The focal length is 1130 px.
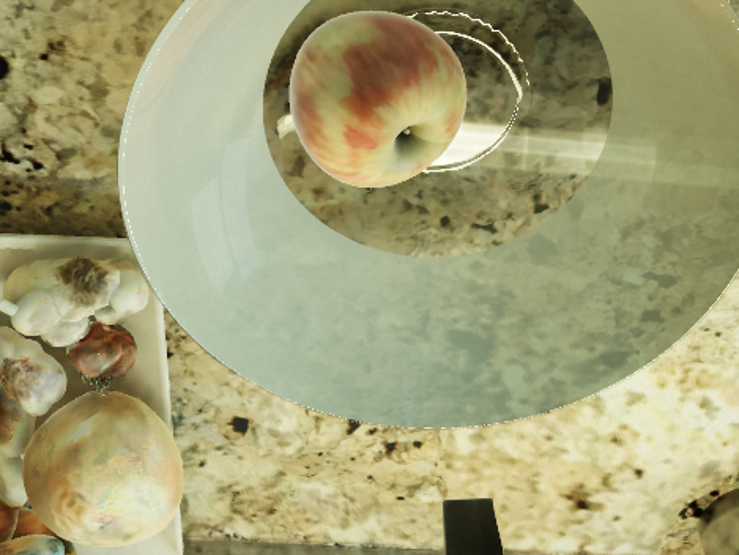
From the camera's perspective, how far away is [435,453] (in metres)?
0.764

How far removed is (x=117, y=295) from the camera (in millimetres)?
608

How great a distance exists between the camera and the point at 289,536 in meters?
0.816

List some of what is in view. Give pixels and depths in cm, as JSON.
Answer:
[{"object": "garlic bulb", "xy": [32, 382], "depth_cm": 64.6}, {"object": "apple", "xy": [394, 81], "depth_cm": 50.3}]

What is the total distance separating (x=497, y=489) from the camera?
31.03 inches

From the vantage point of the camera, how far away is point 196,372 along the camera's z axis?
0.715 metres

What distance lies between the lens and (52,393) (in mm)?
655

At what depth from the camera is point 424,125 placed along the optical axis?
52.7 cm

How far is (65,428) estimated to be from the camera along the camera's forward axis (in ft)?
2.127
